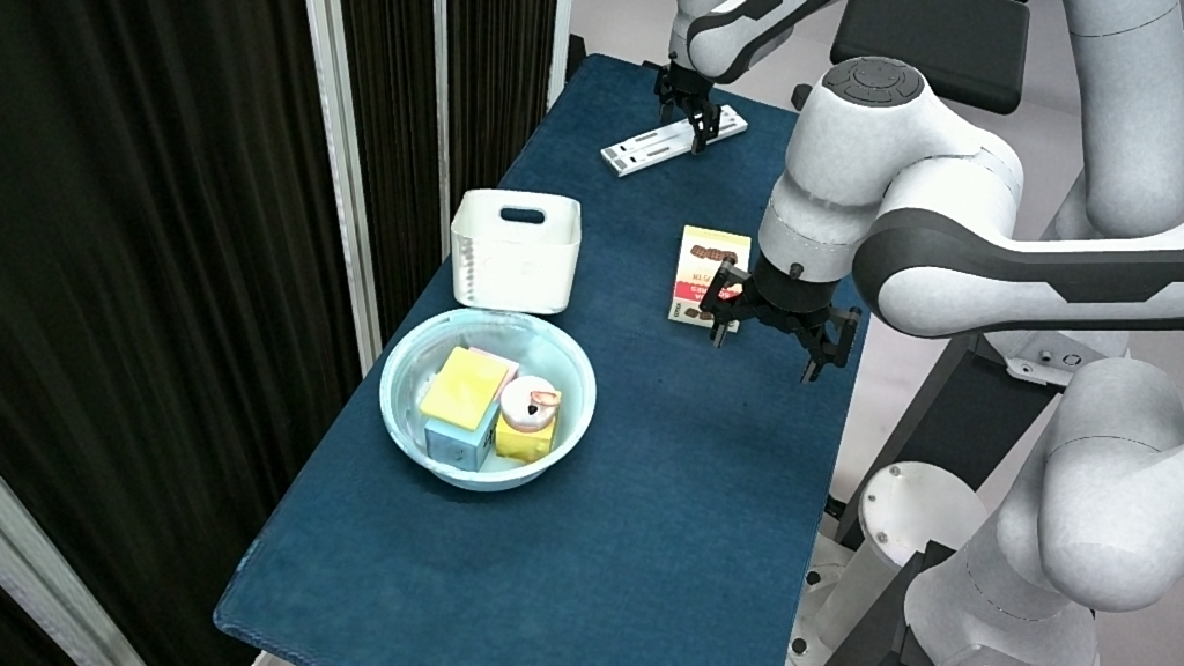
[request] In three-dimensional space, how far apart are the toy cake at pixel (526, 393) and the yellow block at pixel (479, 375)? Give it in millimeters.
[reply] 72
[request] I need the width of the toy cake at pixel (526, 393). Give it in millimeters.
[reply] 68
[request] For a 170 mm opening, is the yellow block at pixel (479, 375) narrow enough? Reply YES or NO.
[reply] YES
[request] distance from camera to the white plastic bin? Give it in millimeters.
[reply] 1189
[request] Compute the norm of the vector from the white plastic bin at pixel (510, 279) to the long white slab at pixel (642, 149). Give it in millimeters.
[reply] 492
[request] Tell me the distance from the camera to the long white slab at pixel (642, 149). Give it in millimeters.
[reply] 1578
